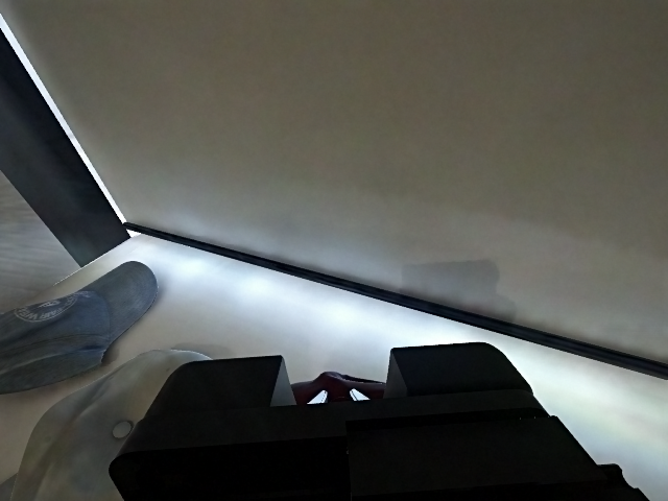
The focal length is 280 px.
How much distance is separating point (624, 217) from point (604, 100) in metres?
0.10

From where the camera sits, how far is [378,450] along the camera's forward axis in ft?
0.12

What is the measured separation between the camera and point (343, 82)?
256 millimetres

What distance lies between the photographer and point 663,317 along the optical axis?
0.26 m

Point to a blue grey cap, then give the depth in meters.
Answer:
(57,336), 0.368 meters

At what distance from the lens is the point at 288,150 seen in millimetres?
324

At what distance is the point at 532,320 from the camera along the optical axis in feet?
1.04

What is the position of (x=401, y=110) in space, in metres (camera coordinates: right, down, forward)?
(0.059, -0.124, 0.249)

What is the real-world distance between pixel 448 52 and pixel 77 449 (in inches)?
17.90

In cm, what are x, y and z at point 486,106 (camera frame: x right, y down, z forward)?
(12.0, -11.3, 22.1)

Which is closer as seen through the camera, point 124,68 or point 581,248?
point 581,248

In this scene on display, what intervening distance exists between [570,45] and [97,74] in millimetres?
530

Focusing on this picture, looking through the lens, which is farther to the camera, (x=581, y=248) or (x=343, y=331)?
(x=343, y=331)

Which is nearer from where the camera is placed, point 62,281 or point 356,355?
point 356,355

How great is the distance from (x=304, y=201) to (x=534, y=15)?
26.0 centimetres

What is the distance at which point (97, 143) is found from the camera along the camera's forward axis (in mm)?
483

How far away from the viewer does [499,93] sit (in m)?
0.21

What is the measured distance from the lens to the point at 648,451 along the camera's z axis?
263 mm
